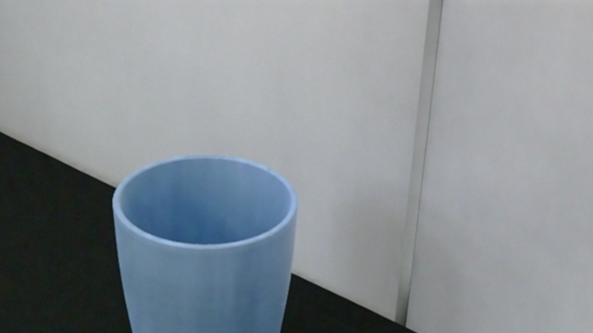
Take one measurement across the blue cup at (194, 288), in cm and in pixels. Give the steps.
Physical span: about 7.1 cm
Edge pixels: (123, 288), (288, 288)
Apparent span = 288 - 123 = 165 px
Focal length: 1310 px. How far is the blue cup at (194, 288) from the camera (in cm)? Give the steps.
Distance from the camera = focal length * physical span / apparent span = 1310 * 7.1 / 165 = 56.4 cm
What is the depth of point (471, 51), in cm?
56.7
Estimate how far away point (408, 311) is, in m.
0.665
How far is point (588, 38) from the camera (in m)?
0.528
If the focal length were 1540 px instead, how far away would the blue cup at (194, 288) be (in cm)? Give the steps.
Distance from the camera = focal length * physical span / apparent span = 1540 * 7.1 / 165 = 66.3 cm
